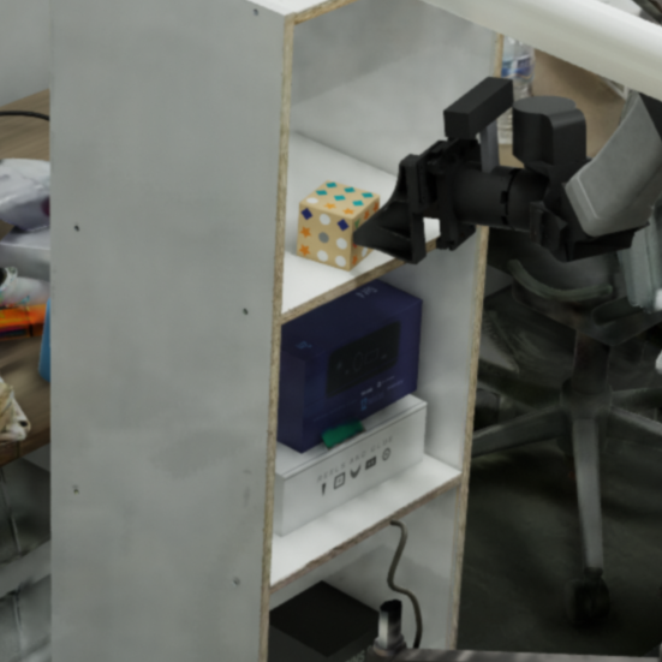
Can you tell how far the puzzle cube located at [320, 219] is from the camera?
[a] 271 centimeters
[b] 384 centimeters
Answer:
a
does the white box located at [363, 460] exceed 510 centimeters in distance from the camera
[a] No
[b] Yes
Answer:
a
How far from the camera would you say the surface at [329, 379] is?
[a] 124 centimeters
[b] 435 centimeters
[c] 286 centimeters
[d] 188 centimeters
Answer:
c
the surface at [433, 294] or the surface at [511, 608] nearer to camera
[a] the surface at [433, 294]
[b] the surface at [511, 608]
Answer:
a
What's the depth to the surface at [183, 656]?
[a] 144 centimeters
[b] 291 centimeters
Answer:
b
Estimate, in the real 3D scene, the distance from the puzzle cube located at [320, 219] to the white box located at [363, 460].
[a] 55 centimeters
[b] 32 centimeters
Answer:
b
